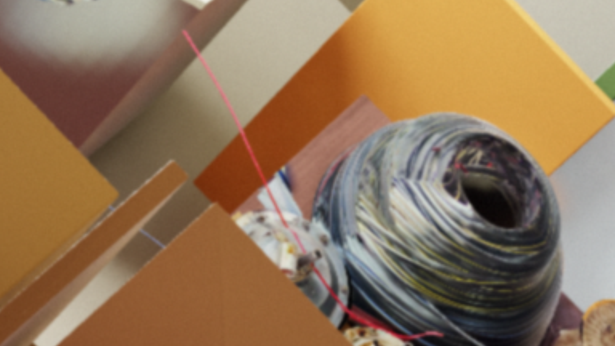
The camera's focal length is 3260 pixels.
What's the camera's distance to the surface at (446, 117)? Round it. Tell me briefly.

Close to 4.5 m.

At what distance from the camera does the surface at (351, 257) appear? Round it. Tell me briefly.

Looks like 4.5 m.

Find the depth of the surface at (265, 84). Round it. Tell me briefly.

I'd estimate 5.8 m.

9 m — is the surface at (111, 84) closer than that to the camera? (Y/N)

Y

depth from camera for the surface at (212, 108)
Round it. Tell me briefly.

Looks like 5.7 m.

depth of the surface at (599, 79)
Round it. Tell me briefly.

Around 5.0 m.

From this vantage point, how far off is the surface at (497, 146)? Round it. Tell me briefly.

Roughly 4.5 m from the viewpoint.

